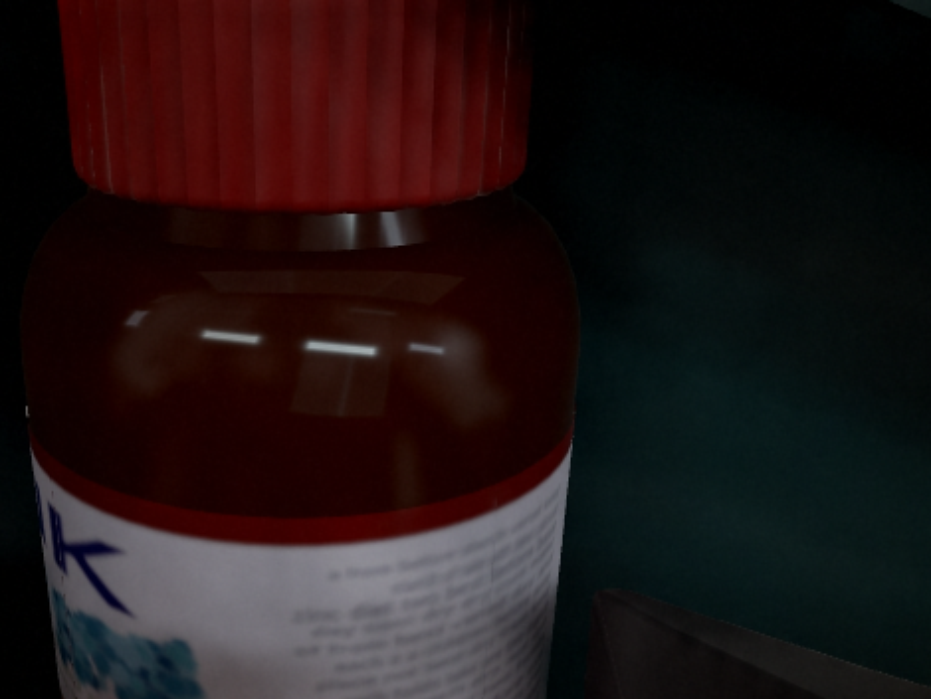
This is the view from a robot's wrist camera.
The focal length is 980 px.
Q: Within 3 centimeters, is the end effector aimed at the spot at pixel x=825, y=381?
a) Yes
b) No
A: b
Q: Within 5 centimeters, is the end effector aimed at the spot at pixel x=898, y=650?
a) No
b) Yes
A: a
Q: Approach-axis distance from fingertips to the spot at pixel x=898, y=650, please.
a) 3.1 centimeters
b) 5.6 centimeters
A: a
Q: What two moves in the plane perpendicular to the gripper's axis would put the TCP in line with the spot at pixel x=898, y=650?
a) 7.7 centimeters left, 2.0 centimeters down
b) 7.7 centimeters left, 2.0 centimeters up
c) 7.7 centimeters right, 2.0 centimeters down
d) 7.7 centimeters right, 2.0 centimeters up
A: c
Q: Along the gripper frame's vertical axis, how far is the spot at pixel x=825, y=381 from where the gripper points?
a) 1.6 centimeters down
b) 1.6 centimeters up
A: b
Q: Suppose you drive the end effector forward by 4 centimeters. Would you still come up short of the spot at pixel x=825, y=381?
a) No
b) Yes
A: a
